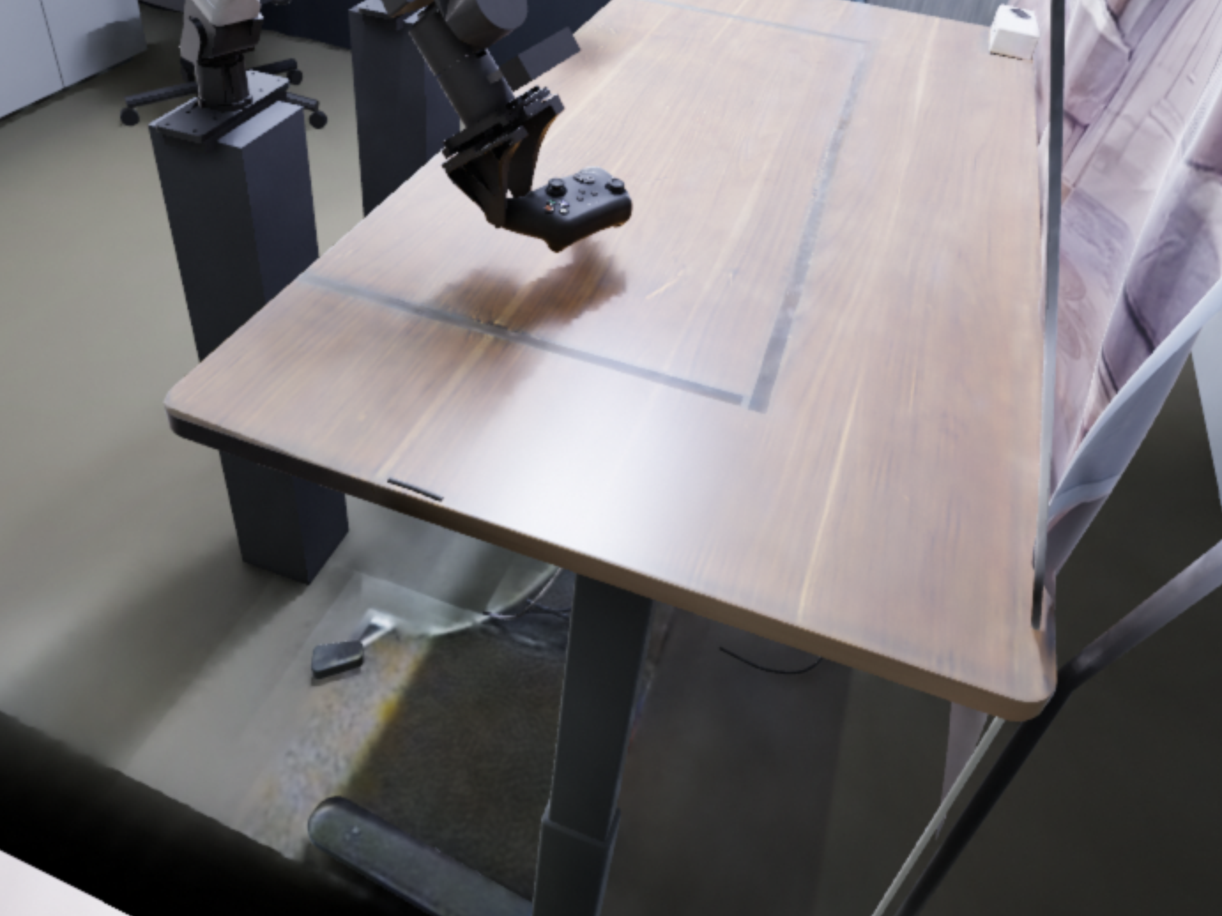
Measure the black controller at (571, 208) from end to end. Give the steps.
Physical size ~ 12.6 cm
Endpoints: (514, 232), (624, 186)
Apparent size = sqrt((624 - 514)**2 + (232 - 186)**2) = 119 px
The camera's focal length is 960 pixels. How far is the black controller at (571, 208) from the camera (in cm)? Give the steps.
Distance from the camera = focal length * physical size / apparent size = 960 * 12.6 / 119 = 101.6 cm
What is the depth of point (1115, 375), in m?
0.77
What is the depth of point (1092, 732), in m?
1.62
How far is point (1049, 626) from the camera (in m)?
0.71
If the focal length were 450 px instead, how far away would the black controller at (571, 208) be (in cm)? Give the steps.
Distance from the camera = focal length * physical size / apparent size = 450 * 12.6 / 119 = 47.6 cm
